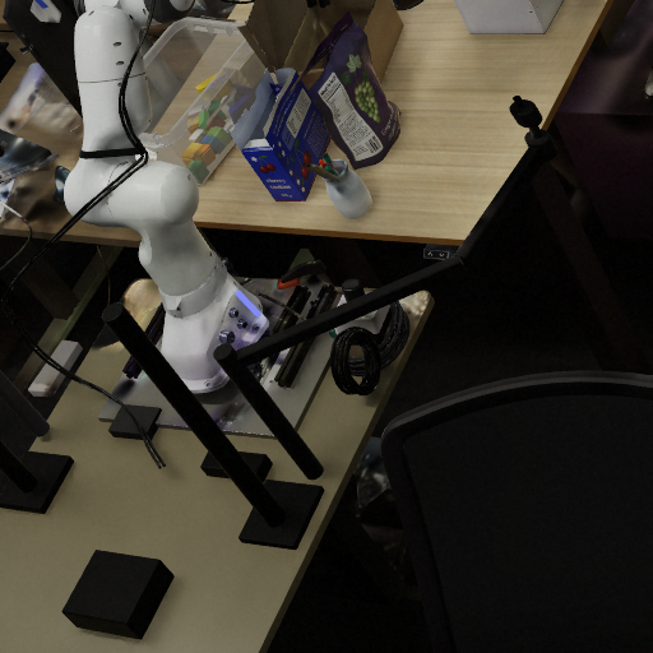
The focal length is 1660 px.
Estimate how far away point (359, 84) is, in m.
2.955
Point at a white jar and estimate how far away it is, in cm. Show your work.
Position in the image: (355, 202)
Opposite edges: (330, 199), (360, 179)
Apparent span = sqrt((360 - 330)^2 + (199 - 179)^2) = 36 px
Physical span ≈ 6.4 cm
Depth = focal length * physical span / apparent span = 1660 * 6.4 / 36 = 295.1 cm
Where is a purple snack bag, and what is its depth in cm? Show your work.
Position in the image: (356, 112)
Opposite edges: (316, 48), (395, 141)
Apparent span = sqrt((395 - 316)^2 + (141 - 48)^2) = 122 px
Physical span ≈ 22.9 cm
Depth = focal length * physical span / apparent span = 1660 * 22.9 / 122 = 311.6 cm
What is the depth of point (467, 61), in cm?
309.3
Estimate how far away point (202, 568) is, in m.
2.640
